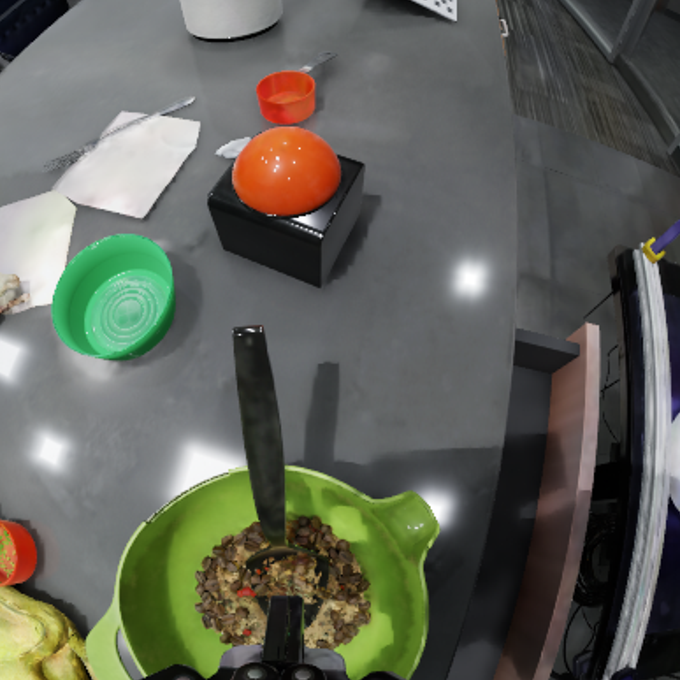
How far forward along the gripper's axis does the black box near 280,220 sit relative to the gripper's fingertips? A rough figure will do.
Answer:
Roughly 0.19 meters.
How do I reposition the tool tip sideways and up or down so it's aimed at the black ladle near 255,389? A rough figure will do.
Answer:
Move the gripper 0.02 meters left and 0.07 meters up.
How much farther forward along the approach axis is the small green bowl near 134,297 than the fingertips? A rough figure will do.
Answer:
Roughly 0.26 meters.
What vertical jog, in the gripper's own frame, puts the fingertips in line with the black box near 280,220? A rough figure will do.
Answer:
0.19 meters up in the tool frame.
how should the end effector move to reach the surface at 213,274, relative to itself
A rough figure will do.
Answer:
0.08 meters left, 0.15 meters up and 0.27 meters forward in the gripper frame.
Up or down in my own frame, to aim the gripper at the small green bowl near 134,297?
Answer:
In gripper coordinates, the vertical direction toward the small green bowl near 134,297 is up.
